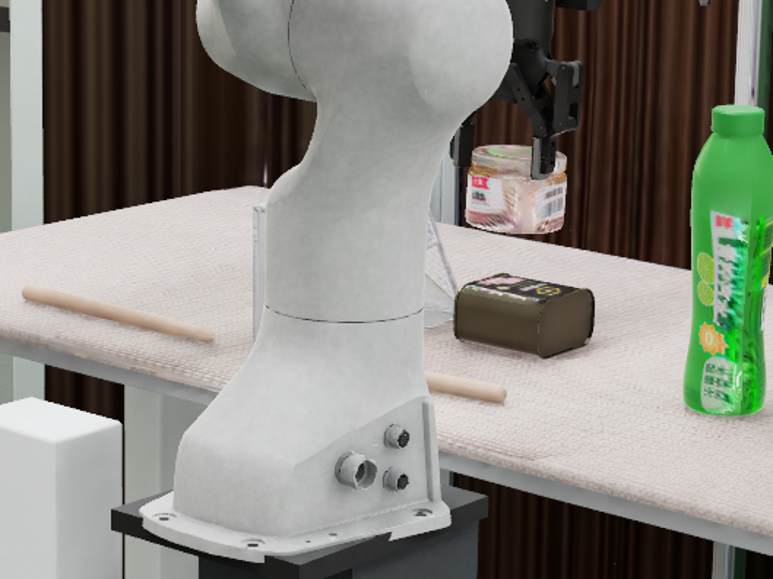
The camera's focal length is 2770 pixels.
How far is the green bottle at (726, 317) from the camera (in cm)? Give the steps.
Real span: about 22.0 cm
Edges: (723, 416), (734, 136)
Apparent span = sqrt((734 - 723)^2 + (416 - 136)^2) = 280 px
Depth = focal length * real span / apparent span = 2770 * 22.0 / 280 = 217.6 cm
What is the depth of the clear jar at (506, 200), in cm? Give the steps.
Real span: about 8.7 cm
Edges: (466, 197), (565, 205)
Apparent span = sqrt((565 - 466)^2 + (205 - 197)^2) = 99 px
Depth = focal length * real span / apparent span = 2770 * 8.7 / 99 = 243.4 cm
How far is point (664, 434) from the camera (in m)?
2.133
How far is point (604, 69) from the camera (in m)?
2.809
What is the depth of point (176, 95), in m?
3.084
